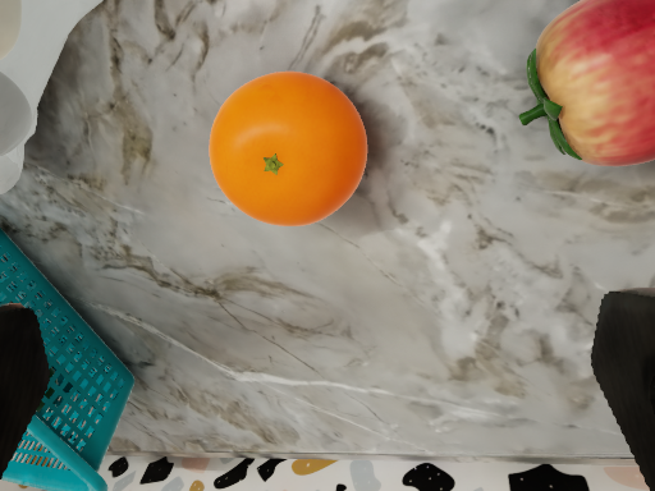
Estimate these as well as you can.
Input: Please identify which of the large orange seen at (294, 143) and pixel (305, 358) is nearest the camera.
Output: The large orange seen at (294, 143)
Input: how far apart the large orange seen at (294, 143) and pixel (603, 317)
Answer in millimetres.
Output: About 158 mm
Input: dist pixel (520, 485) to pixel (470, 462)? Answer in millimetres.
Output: About 40 mm
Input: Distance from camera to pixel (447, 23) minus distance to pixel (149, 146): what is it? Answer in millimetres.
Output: About -103 mm
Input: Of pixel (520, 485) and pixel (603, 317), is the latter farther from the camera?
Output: No
